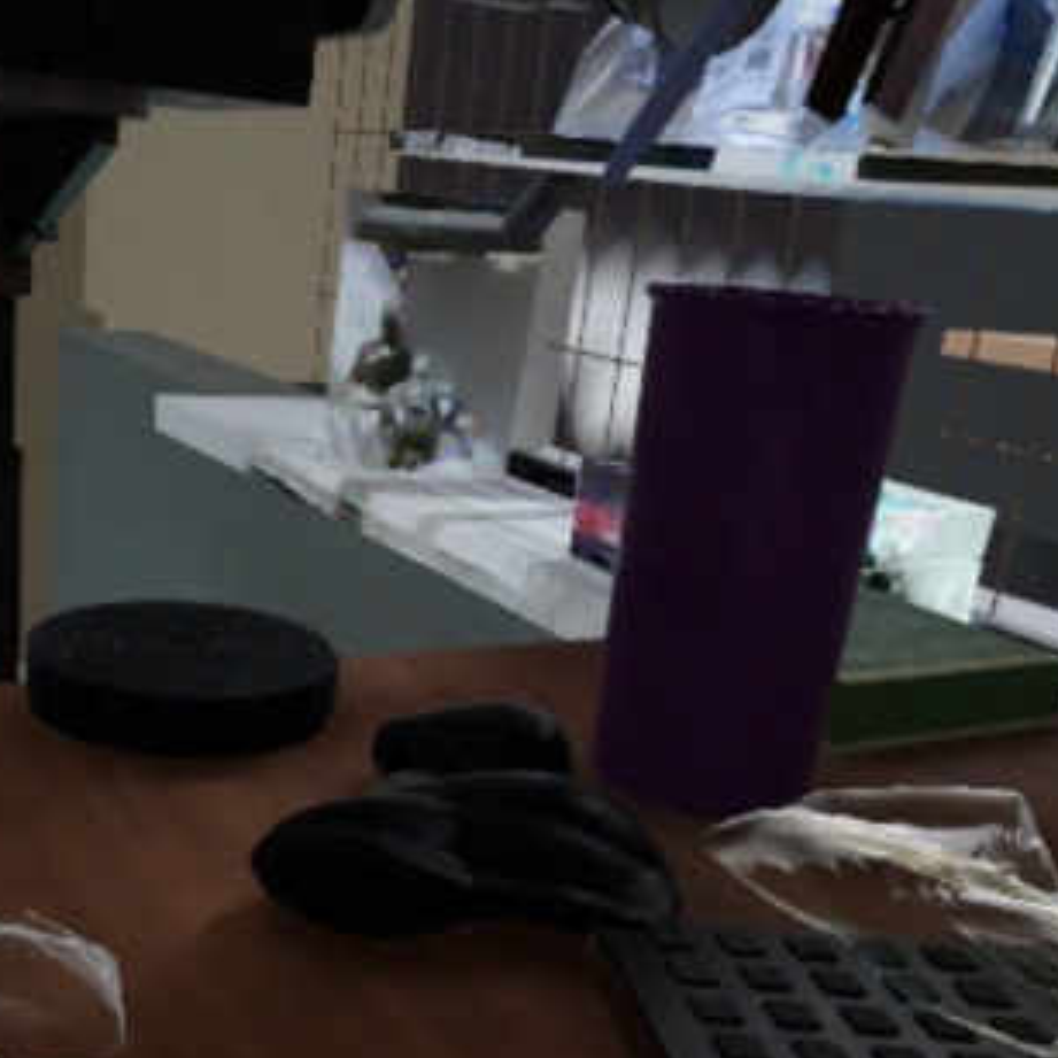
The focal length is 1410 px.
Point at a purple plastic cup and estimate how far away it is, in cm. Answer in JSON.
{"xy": [804, 477], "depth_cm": 43.8}
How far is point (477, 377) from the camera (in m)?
1.33
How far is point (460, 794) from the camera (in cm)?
41.6
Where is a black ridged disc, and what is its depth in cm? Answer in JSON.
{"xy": [115, 649], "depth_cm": 52.3}
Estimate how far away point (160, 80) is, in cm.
71.9
